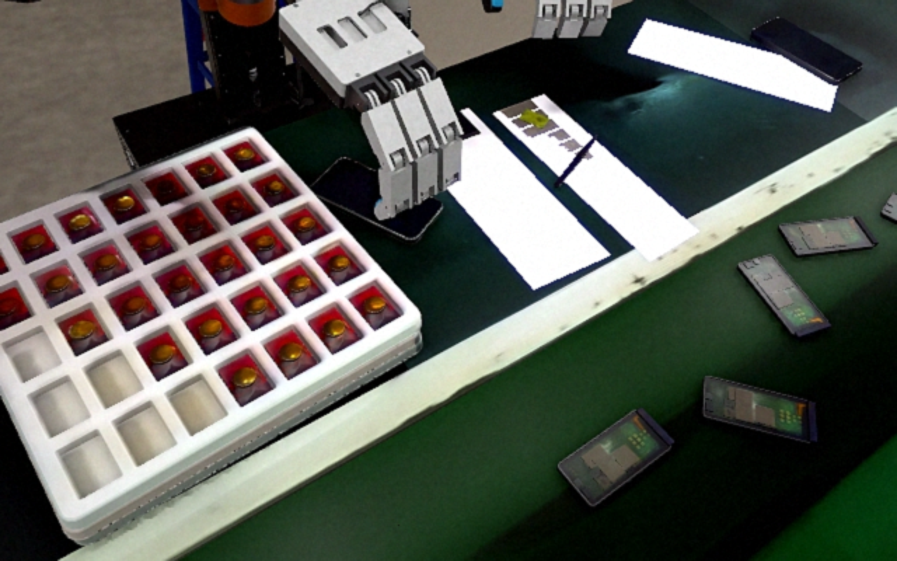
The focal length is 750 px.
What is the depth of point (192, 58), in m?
1.956
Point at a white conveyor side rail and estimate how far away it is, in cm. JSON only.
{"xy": [541, 326], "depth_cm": 82.7}
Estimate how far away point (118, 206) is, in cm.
83.2
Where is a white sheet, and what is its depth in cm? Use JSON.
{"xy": [523, 209], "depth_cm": 93.7}
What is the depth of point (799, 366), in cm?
82.4
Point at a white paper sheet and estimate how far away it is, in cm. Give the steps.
Pixel: (691, 46)
Endpoints: (637, 34), (835, 92)
Apparent size = √((835 - 637)² + (92 - 34)²) = 206 px
Physical size ≈ 31.1 cm
Distance from the camera = focal length · physical size / apparent size = 750 · 31.1 / 206 = 113.2 cm
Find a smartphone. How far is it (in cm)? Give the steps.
Pixel: (799, 49)
Endpoints: (761, 25), (851, 76)
Apparent size = √((851 - 761)² + (76 - 25)²) = 103 px
Physical size ≈ 16.7 cm
Distance from the camera = focal length · physical size / apparent size = 750 · 16.7 / 103 = 121.6 cm
